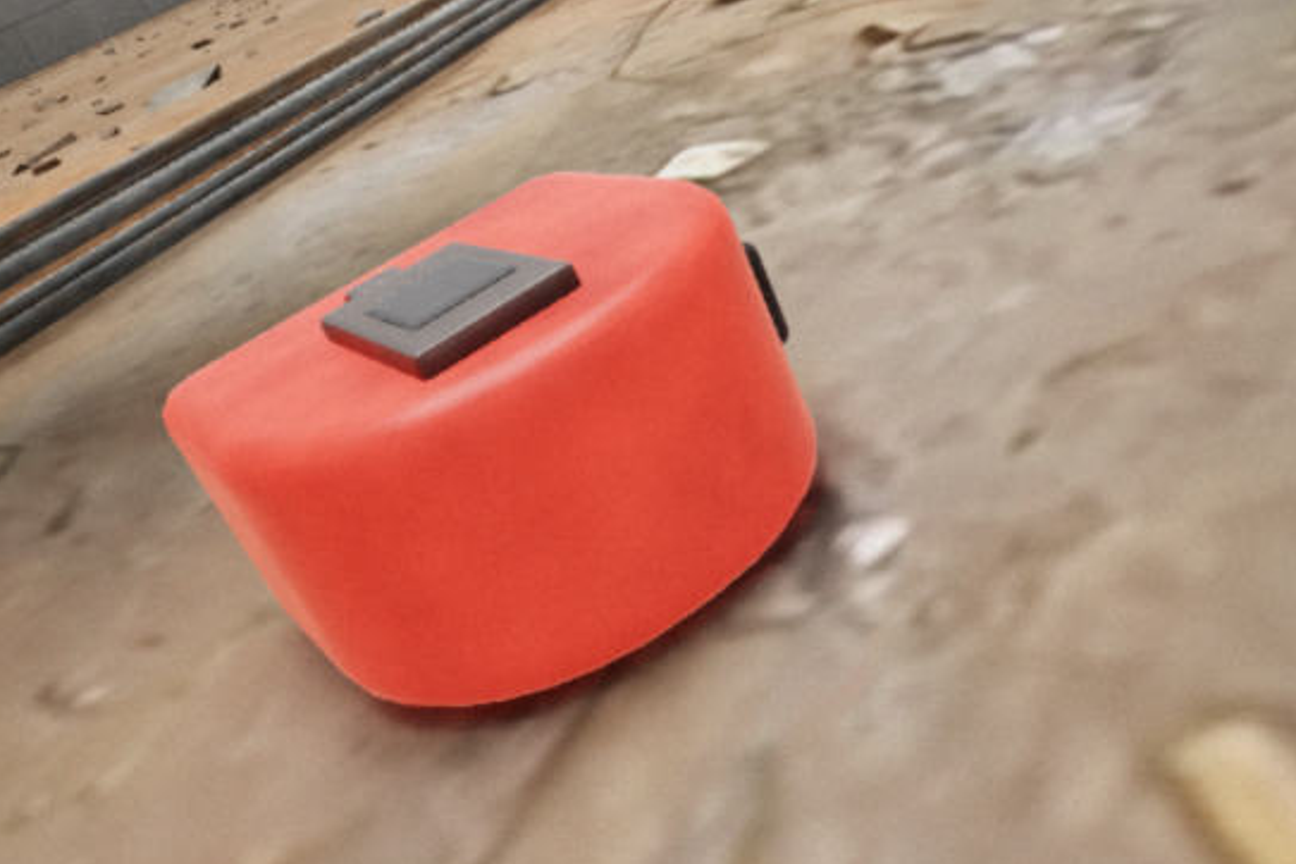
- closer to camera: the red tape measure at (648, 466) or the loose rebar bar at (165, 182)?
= red tape measure
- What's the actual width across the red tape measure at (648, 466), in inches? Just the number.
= 2.6
